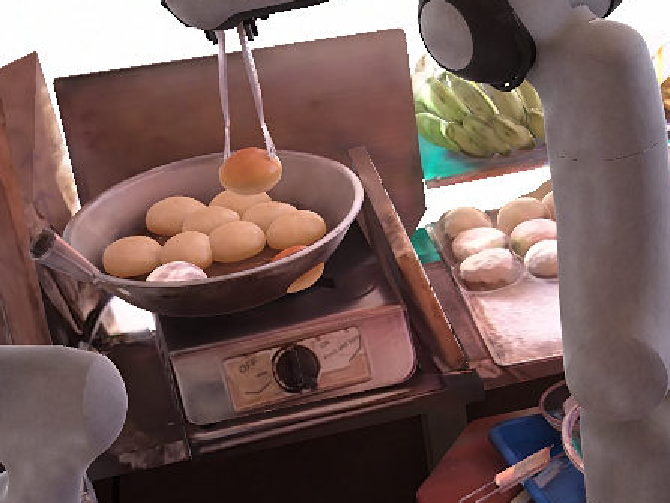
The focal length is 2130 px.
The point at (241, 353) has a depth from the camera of 2.57m.
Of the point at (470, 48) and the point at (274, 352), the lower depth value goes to the point at (470, 48).
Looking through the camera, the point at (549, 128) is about 1.92m away.
